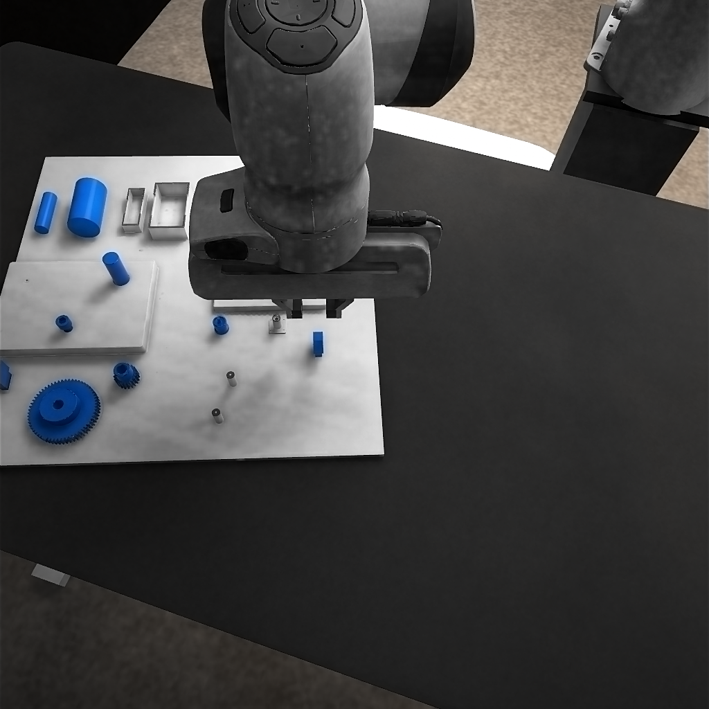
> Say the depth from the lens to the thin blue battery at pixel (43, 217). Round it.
The image puts the thin blue battery at pixel (43, 217) at a depth of 65cm.
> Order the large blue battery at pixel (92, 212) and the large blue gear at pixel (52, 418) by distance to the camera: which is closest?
In the comparison between the large blue battery at pixel (92, 212) and the large blue gear at pixel (52, 418), the closer to the camera is the large blue gear.
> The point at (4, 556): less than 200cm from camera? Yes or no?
yes
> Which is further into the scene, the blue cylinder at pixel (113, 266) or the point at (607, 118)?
As for the blue cylinder at pixel (113, 266) and the point at (607, 118), the farther away is the point at (607, 118).
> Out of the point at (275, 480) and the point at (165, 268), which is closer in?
Looking at the point at (275, 480) and the point at (165, 268), the camera sits closer to the point at (275, 480).
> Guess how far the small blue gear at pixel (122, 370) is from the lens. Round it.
In this image, the depth of the small blue gear at pixel (122, 370) is roughly 57cm.
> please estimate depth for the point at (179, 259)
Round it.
Looking through the camera, the point at (179, 259) is about 65cm away.
